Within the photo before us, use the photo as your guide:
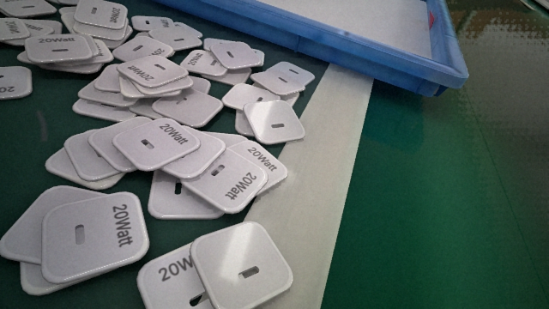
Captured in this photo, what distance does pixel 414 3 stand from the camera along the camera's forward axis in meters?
0.45

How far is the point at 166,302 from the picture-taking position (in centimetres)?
9.8

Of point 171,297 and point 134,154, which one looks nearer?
point 171,297

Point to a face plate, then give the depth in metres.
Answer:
(21, 247), 0.101 metres

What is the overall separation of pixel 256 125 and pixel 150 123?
5.4cm

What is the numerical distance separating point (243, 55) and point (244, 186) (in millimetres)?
125

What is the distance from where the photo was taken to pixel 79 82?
0.579ft

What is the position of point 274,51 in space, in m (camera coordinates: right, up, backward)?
(0.000, 0.087, -0.261)

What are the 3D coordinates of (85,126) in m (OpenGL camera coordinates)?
(-0.093, 0.014, -0.152)

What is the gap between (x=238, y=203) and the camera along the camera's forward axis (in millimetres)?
127

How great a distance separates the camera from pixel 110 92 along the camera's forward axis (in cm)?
16.8

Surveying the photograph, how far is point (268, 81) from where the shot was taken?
0.21 m

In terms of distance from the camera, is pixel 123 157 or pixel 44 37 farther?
pixel 44 37

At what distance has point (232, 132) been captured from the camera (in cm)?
17.1

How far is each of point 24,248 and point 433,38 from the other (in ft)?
1.20

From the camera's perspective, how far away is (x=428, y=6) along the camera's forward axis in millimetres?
440
